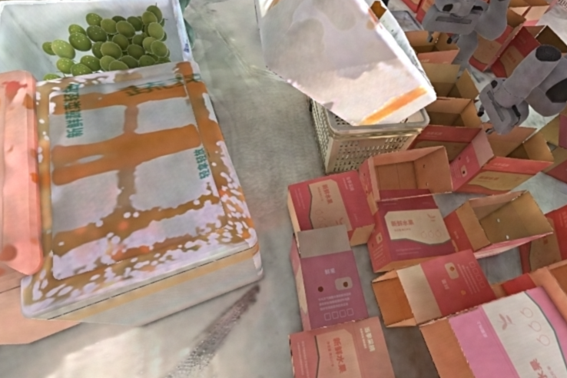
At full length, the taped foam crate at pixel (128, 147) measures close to 0.747 metres.
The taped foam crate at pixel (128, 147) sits 0.680 metres from the camera.
